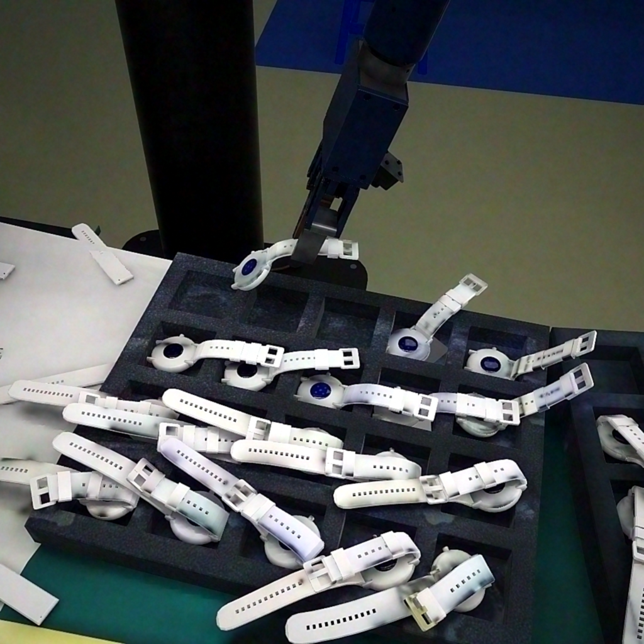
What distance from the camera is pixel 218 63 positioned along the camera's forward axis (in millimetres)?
791

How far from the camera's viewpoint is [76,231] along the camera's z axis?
2.686ft

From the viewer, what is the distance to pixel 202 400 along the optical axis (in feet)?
1.963

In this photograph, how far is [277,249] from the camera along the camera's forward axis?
25.84 inches

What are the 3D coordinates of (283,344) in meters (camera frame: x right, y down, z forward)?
(-0.038, 0.023, 0.673)

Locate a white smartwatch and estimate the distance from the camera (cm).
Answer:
(319, 390), 64.7 cm

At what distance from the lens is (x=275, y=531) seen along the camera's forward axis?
530 millimetres

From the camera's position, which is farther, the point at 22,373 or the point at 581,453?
the point at 22,373

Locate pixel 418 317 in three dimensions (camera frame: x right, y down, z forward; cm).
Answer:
(10.0, -0.4, 70.8)

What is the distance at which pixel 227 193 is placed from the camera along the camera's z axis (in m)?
0.927

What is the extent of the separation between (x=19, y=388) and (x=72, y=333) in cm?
10.2

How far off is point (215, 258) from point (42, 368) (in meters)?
0.367

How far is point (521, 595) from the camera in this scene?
1.701 ft

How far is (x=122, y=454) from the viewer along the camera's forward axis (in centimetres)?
58.7

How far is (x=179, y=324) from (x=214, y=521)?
0.709 feet

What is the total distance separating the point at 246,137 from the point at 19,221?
46.0 centimetres

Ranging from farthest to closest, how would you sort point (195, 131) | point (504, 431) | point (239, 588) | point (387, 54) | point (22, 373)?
point (195, 131), point (22, 373), point (504, 431), point (239, 588), point (387, 54)

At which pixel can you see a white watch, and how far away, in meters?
[189, 514], 0.544 meters

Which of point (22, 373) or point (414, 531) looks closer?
point (414, 531)
